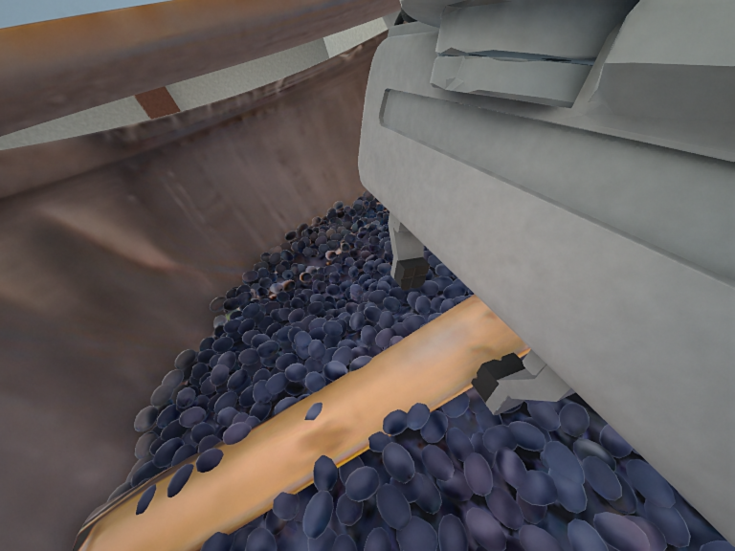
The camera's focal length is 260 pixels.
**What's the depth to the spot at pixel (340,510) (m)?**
0.105

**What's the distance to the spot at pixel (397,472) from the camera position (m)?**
0.104

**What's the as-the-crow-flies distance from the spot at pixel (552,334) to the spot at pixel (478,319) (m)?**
0.070

